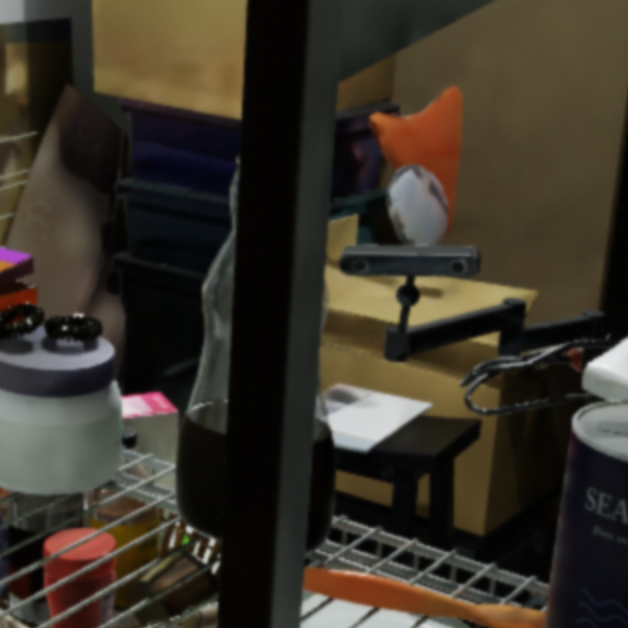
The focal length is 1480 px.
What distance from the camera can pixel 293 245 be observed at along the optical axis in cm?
51.8

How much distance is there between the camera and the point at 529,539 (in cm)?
312.6

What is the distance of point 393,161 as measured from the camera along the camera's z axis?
3123 mm

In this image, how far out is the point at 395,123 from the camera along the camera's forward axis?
3.078 meters

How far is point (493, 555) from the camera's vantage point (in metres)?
3.002

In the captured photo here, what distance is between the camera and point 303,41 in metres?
0.499

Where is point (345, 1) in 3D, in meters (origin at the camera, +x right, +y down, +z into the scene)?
(0.010, -0.108, 0.523)

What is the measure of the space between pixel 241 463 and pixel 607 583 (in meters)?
0.238

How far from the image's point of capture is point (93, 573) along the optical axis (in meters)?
1.206

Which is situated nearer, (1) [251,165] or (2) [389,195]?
(1) [251,165]

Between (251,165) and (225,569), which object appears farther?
(225,569)

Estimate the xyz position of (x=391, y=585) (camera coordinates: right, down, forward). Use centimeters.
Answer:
(4.2, 14.9, 81.6)

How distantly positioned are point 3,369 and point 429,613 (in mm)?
300

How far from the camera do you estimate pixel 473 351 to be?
283.1 centimetres

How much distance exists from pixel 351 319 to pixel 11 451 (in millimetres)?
2086

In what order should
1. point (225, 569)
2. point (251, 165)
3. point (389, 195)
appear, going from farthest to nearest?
1. point (389, 195)
2. point (225, 569)
3. point (251, 165)

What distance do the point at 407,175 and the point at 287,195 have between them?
2.469 meters
